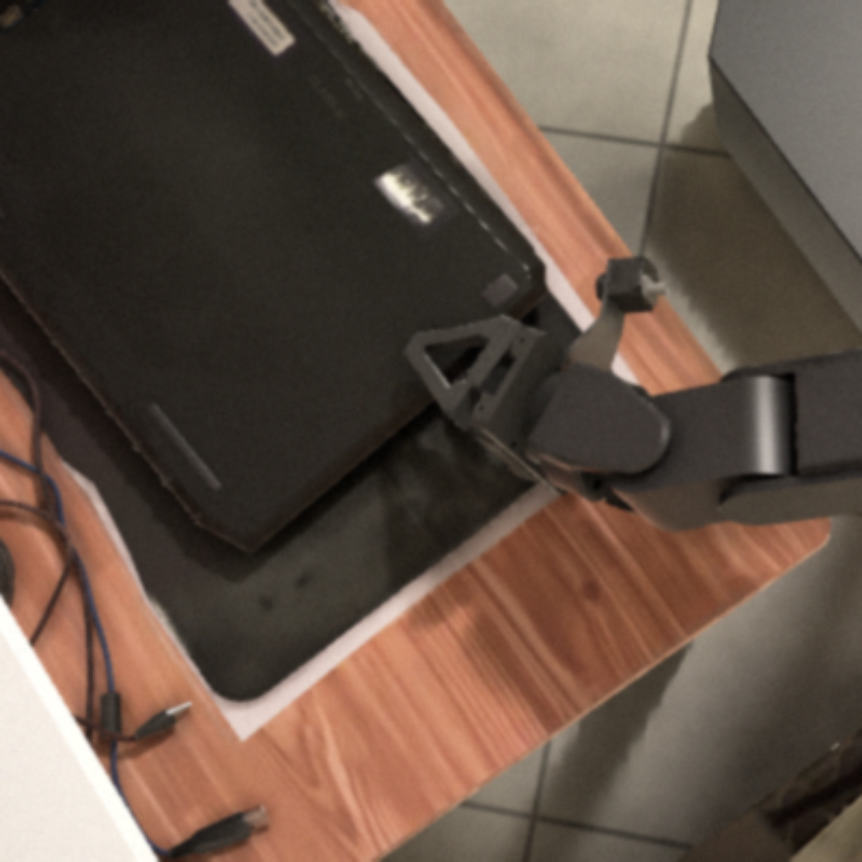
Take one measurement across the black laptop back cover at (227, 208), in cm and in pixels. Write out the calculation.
Physical size ≈ 26.3 cm
Opposite edges: (60, 349), (383, 79)
Size in pixels = √((383 - 60)² + (349 - 79)²) = 421 px
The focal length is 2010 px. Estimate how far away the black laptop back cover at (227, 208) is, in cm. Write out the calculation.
Depth = focal length · physical size / size in pixels = 2010 · 26.3 / 421 = 125.6 cm
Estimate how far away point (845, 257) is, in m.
1.886
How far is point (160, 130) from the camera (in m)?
1.276
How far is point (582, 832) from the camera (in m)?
1.992
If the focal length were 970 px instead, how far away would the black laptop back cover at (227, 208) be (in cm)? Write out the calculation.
Depth = focal length · physical size / size in pixels = 970 · 26.3 / 421 = 60.6 cm
